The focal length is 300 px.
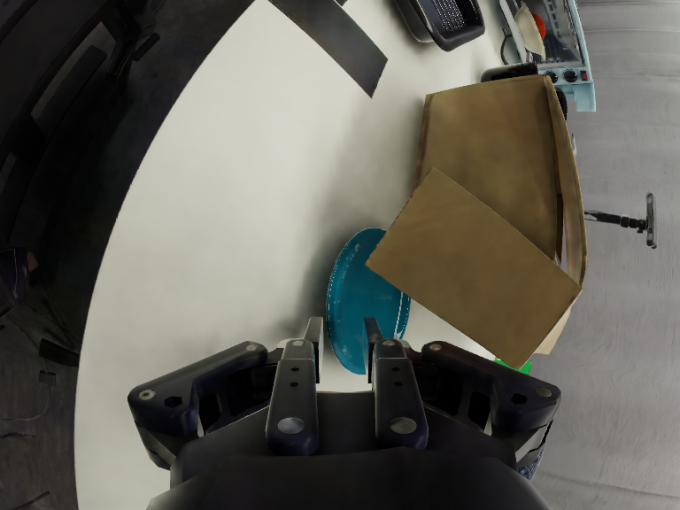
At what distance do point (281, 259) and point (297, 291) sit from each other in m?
0.021

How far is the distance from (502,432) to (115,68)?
0.327 meters

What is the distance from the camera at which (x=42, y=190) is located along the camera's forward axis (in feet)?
1.571

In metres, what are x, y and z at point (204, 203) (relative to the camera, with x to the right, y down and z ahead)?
(-0.061, -0.023, 0.121)

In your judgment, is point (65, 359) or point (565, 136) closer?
point (565, 136)

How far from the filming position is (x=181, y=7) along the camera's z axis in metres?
0.636

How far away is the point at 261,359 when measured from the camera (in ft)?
0.346

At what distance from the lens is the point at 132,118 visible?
2.080 feet

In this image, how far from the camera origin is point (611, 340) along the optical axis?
67.4 cm

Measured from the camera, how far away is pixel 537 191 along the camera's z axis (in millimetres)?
152

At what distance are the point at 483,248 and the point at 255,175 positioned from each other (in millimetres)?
118

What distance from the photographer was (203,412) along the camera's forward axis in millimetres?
91

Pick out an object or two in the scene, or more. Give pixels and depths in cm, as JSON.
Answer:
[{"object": "cream dish", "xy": [529, 33], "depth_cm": 42.1}, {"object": "brown cardboard box", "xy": [507, 159], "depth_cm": 17.0}]

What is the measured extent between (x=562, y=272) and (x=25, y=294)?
0.364 meters

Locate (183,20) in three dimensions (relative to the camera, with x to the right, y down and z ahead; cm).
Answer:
(-51.5, -77.1, 65.9)

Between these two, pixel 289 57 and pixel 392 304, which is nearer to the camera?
pixel 289 57

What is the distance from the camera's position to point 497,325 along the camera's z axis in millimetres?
136

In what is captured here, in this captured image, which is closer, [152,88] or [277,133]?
[277,133]
